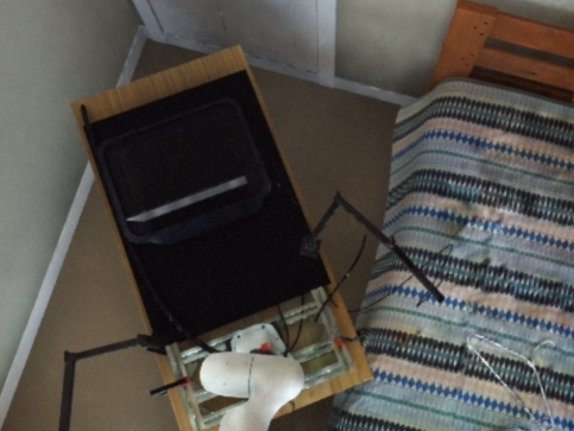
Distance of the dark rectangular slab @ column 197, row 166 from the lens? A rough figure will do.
Roughly 186 cm.

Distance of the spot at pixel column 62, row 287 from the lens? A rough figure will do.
Roughly 287 cm.

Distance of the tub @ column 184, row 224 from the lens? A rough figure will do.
Roughly 182 cm.

